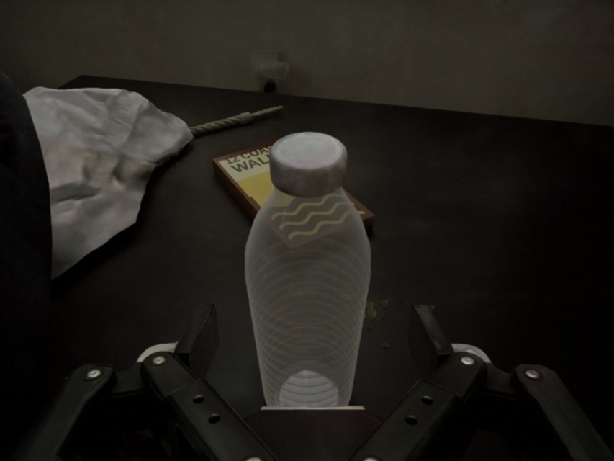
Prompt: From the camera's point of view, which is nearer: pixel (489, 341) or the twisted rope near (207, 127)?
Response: Pixel (489, 341)

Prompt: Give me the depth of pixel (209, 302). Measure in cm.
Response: Around 34.4 centimeters

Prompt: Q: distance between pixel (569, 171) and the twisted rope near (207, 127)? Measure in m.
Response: Around 0.485 meters

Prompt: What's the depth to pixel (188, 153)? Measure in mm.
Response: Around 532 millimeters

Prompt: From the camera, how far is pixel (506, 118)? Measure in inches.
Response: Around 23.7 inches

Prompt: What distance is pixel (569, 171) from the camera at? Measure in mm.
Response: Around 492 millimeters

